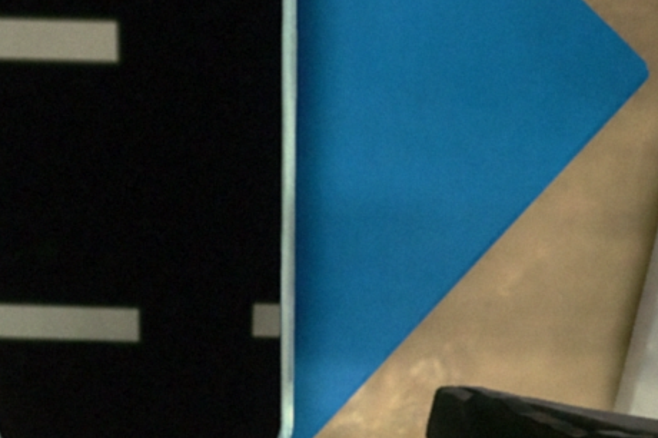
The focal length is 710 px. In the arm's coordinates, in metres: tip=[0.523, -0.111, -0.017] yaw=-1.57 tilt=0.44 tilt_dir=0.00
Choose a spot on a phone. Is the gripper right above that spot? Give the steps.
Phone: pixel (152, 332)
Where the gripper would land: (215, 324)
Offset right in the image ≈ -0.015 m
Offset up in the image ≈ -0.002 m
Image right, in the arm's axes = (cos(yaw), sin(yaw)) = (cos(-1.57), sin(-1.57)) = (0.001, -1.000)
Image up, in the arm's axes = (-sin(yaw), cos(yaw)) = (1.000, 0.001)
Move = offset right × image right + offset up × image up = -0.015 × (0.001, -1.000) + (-0.002) × (1.000, 0.001) = (-0.002, 0.015) m
Goal = tip + move = (0.523, -0.111) + (-0.002, 0.015) = (0.521, -0.096) m
Length of the move = √((-0.002)² + 0.015²) = 0.015 m
Lined up (within 0.02 m)? 0.015 < 0.02, so yes
